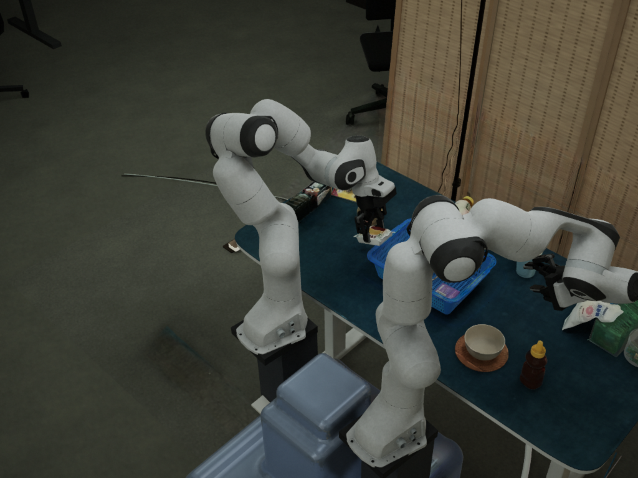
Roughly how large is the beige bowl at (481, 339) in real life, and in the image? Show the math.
Actual size ≈ 11.9 cm
Edges: (464, 342), (505, 342)
Apparent size = 505 - 464 = 41 px
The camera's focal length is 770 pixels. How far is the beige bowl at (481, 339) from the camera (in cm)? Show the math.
Depth = focal length * actual size / apparent size = 770 * 11.9 / 41 = 223.5 cm
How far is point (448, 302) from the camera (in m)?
2.30
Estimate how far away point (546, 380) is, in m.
2.20
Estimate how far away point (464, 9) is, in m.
3.11
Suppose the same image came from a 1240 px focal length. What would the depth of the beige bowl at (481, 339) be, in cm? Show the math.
Depth = focal length * actual size / apparent size = 1240 * 11.9 / 41 = 359.9 cm
